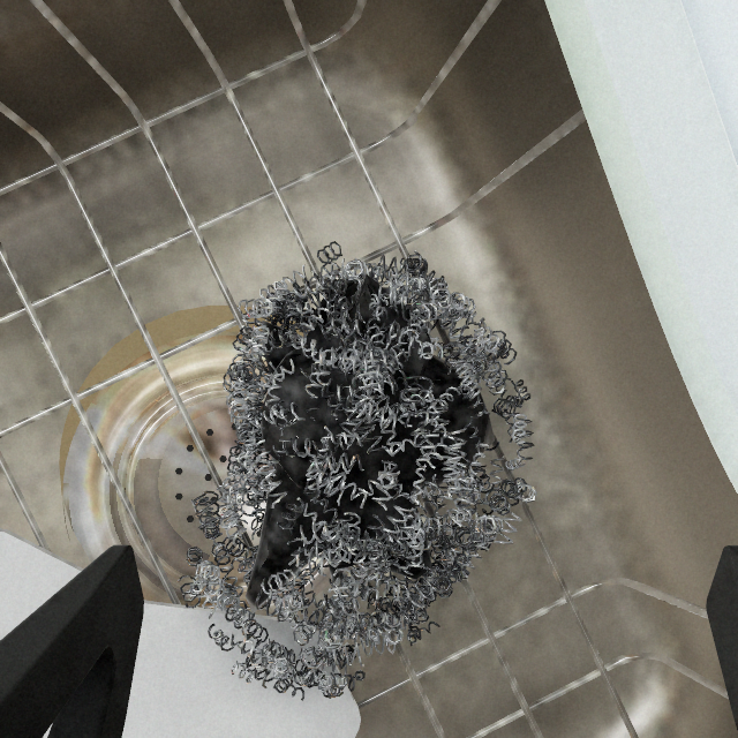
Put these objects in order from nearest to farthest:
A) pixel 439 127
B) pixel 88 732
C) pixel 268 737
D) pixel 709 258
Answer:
1. pixel 709 258
2. pixel 88 732
3. pixel 268 737
4. pixel 439 127

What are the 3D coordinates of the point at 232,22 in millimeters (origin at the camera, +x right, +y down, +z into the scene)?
(-40, -102, 235)

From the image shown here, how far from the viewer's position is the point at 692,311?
0.09 metres

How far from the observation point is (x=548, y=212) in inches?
9.03

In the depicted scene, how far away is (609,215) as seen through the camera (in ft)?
0.64

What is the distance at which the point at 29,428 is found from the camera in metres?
0.27

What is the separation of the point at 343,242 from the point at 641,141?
7.56 inches

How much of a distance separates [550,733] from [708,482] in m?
0.12

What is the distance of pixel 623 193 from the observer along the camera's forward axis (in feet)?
0.29

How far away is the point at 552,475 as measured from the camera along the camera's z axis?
275mm

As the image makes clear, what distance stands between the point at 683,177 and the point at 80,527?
241 mm

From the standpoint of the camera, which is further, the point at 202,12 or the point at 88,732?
the point at 202,12

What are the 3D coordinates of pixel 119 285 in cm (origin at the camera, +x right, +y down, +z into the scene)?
(-6.6, -2.2, 21.1)

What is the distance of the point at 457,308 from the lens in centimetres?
19.3

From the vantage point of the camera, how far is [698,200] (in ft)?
0.28

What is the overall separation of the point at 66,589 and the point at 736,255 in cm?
9.2

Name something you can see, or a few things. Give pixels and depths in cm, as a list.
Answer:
- wire drainer basket [113, 270]: 21.1 cm
- gray steel wool scrubber [364, 465]: 18.8 cm

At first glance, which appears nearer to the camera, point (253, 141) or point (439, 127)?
point (253, 141)
